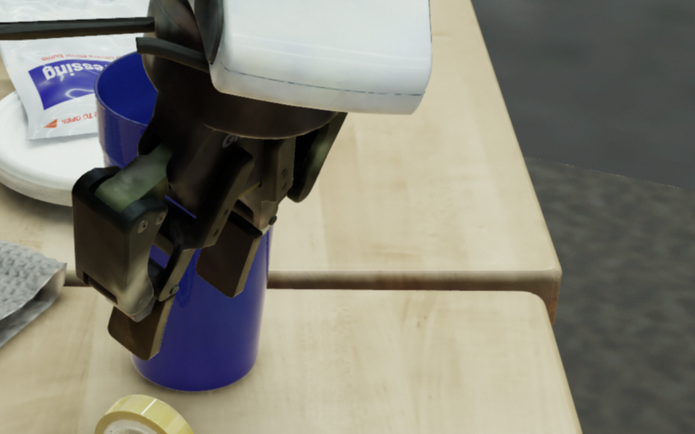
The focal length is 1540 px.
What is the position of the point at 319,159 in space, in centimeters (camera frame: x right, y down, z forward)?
(-1.1, -2.3, 61.7)

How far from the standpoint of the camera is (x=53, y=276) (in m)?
0.792

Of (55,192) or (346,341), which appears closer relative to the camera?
(346,341)

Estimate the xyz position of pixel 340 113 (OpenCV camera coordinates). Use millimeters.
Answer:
(-3, -41, 606)

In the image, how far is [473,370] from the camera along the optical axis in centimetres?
76.8

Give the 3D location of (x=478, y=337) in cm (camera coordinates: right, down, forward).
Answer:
(6.7, 6.2, 79.2)

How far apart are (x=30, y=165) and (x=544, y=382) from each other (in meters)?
0.317

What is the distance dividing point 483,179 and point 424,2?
0.478 meters

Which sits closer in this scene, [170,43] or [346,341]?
[170,43]

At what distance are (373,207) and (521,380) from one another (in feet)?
0.572

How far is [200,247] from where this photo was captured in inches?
21.83

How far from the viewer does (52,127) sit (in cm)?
91.7

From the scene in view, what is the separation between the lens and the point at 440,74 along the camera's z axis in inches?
41.34

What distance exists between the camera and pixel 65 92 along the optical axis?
3.052 feet

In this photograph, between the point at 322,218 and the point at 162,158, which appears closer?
the point at 162,158

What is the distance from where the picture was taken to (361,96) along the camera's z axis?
0.445 m

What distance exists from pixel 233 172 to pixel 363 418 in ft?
0.736

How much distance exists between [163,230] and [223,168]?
0.118 feet

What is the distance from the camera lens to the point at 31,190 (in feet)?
2.810

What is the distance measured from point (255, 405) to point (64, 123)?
26.7 cm

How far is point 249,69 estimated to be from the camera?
43.4 centimetres

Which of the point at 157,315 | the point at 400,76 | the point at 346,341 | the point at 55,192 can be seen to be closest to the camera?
the point at 400,76

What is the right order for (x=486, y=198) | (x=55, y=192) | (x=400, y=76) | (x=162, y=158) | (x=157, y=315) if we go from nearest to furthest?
1. (x=400, y=76)
2. (x=162, y=158)
3. (x=157, y=315)
4. (x=55, y=192)
5. (x=486, y=198)
